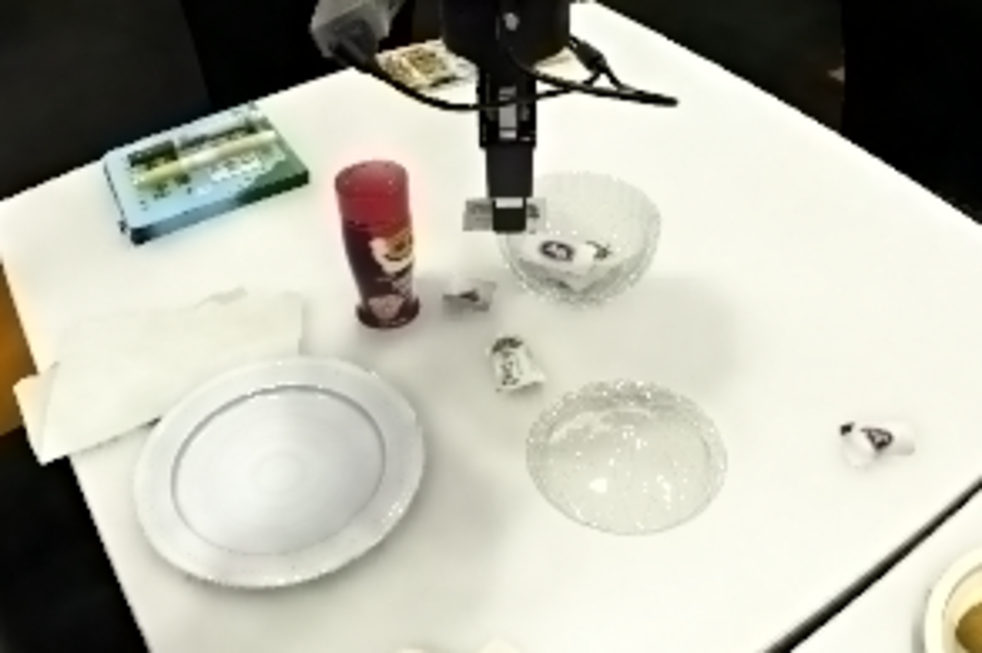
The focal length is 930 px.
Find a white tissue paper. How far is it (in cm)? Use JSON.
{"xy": [202, 339], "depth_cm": 67.6}
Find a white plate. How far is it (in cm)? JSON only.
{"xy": [269, 480], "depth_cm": 58.3}
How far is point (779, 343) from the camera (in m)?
0.648
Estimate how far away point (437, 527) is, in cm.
55.5
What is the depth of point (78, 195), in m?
0.839
